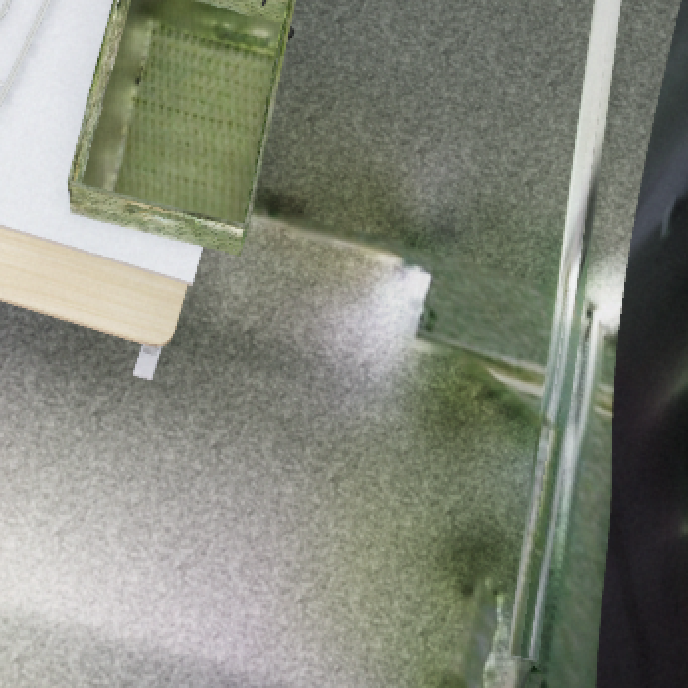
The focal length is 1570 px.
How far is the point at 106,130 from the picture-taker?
2.32 meters

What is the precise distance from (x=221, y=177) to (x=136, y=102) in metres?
0.17

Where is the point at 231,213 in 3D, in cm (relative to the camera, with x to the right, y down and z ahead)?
(-16.6, -19.3, 231.1)

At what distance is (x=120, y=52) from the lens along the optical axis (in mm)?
2346

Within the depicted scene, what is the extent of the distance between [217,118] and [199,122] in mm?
28

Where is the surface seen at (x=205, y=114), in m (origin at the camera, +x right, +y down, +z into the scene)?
(-0.208, -0.346, 2.343)

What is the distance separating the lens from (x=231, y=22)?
7.824ft

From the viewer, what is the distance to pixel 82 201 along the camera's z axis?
222.7 cm

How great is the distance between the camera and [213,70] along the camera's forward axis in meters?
2.36

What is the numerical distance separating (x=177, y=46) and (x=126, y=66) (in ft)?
0.28

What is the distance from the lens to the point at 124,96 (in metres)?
2.33

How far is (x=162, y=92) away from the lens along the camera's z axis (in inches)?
92.20

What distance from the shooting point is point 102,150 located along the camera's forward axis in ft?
7.57

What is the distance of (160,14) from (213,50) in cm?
9.9
